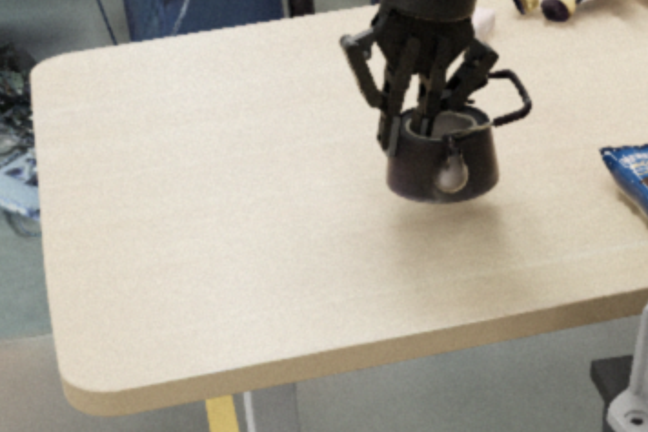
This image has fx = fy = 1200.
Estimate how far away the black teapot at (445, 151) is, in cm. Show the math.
Actual size ≈ 13.1 cm
Edges: (385, 179), (529, 113)
Size in pixels = √((529 - 385)² + (179 - 113)²) = 158 px
Distance from the camera = focal length × actual size / size in pixels = 1200 × 13.1 / 158 = 99.5 cm
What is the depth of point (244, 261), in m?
0.999
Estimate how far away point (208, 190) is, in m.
1.112
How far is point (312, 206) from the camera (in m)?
1.069
